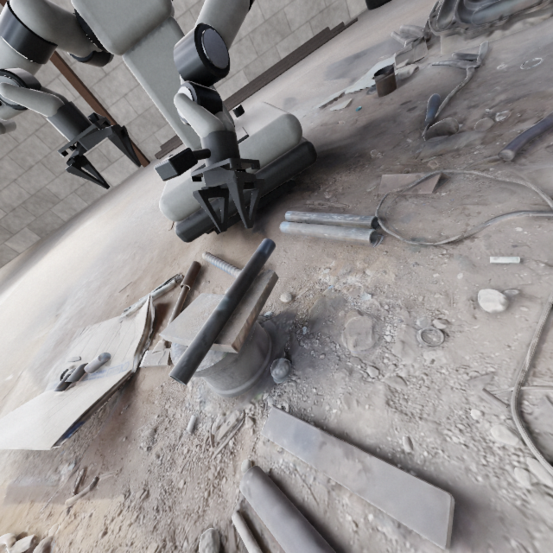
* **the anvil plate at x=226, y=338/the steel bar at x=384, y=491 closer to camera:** steel bar
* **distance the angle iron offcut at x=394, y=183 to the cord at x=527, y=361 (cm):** 44
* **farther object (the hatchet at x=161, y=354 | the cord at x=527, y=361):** hatchet
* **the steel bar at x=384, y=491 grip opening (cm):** 4
